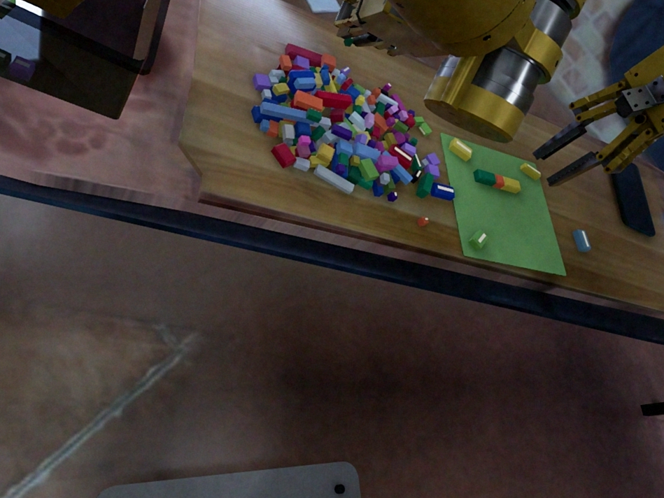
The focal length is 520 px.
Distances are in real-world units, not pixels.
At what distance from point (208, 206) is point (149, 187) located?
5.9 centimetres

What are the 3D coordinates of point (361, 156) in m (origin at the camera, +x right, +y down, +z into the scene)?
(0.035, -0.111, 0.625)

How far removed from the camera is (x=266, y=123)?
0.584 metres

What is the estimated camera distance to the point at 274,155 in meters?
0.579

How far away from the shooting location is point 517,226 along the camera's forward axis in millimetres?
742

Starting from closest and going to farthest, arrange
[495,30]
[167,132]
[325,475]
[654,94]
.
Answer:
[495,30], [167,132], [654,94], [325,475]

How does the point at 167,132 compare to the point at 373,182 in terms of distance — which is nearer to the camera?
the point at 167,132

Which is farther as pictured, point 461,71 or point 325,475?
point 325,475

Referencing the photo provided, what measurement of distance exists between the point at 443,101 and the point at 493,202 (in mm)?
466

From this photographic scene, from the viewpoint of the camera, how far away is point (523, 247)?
729mm

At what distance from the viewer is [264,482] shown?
863 millimetres

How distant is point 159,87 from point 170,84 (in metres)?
0.014

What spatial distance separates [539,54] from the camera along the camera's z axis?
0.301 meters

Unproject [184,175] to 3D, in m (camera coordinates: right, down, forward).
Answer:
(-0.148, -0.073, 0.524)

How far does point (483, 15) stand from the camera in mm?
236

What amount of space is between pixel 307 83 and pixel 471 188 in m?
0.273

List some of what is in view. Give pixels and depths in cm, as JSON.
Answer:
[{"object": "green rectangular sheet", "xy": [509, 211], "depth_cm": 74.7}, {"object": "black slab", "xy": [640, 213], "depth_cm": 92.1}]

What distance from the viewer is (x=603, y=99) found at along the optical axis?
664mm
